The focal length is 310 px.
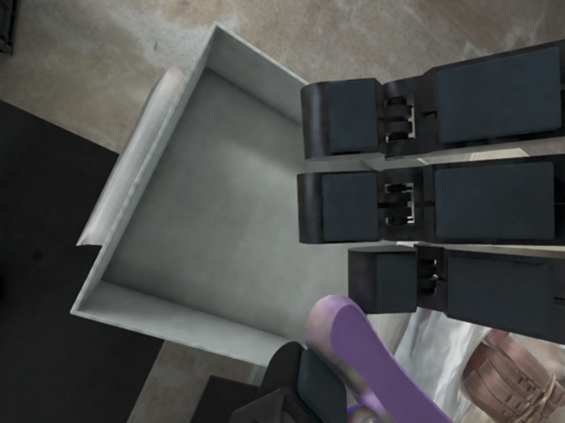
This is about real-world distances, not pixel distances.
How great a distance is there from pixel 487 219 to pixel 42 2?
3.517 ft

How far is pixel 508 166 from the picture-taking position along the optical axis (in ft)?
0.297

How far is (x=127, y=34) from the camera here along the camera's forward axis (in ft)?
2.722

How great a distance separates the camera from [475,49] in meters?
1.269

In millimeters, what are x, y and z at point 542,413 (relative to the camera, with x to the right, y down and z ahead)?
(170, 132, 201)

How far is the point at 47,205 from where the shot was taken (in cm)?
45.8

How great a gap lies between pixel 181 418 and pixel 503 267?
1.110 m

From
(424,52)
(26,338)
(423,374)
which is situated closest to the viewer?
(423,374)

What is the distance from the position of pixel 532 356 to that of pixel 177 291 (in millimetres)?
256

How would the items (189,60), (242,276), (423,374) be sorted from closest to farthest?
(423,374)
(242,276)
(189,60)

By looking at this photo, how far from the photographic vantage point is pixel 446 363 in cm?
18.7

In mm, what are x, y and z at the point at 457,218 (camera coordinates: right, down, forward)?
(55, 2, 96)

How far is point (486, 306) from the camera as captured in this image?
10.6 cm

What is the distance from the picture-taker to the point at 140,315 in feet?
0.691

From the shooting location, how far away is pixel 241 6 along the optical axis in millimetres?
930

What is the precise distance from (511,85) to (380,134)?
0.037 meters

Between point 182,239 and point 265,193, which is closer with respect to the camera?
point 182,239

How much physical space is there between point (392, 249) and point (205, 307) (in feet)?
0.645

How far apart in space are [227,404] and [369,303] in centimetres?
92.4

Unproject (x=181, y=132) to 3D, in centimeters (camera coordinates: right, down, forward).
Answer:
(-8.4, -6.6, 25.6)

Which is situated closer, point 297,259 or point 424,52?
point 297,259

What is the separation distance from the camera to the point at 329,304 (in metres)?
0.107

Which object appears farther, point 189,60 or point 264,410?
point 189,60
